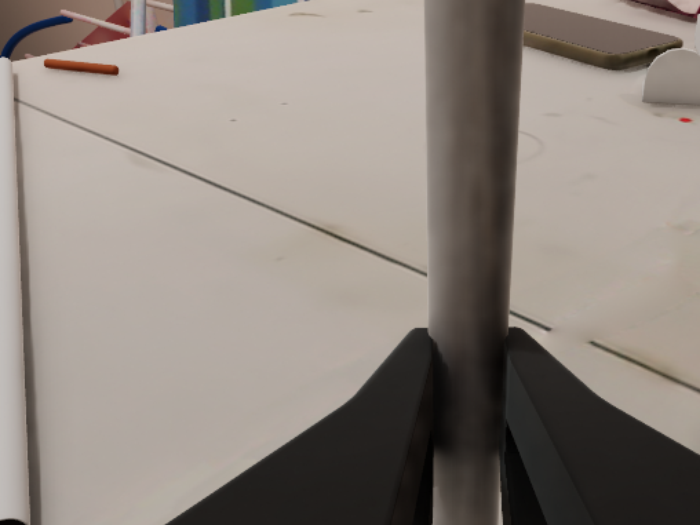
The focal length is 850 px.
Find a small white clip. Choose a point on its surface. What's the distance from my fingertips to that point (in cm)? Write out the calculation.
Where the fingertips would meet: pixel (466, 364), depth ~ 12.4 cm
Small white clip: pixel (685, 87), depth ~ 53.0 cm
Forward = object depth - fingertip depth = 53.0 - 12.4 = 40.6 cm
Right of the fingertips ~ 14.8 cm
Down from the fingertips ~ -15.1 cm
Distance = sqrt(forward**2 + right**2 + down**2) = sqrt(40.6**2 + 14.8**2 + (-15.1)**2) = 45.8 cm
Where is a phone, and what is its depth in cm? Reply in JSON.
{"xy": [626, 44], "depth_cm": 61.8}
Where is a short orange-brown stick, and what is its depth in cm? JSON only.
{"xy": [87, 69], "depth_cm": 60.9}
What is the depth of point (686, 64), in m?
0.523
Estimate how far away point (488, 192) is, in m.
0.098
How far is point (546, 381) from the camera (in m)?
0.093
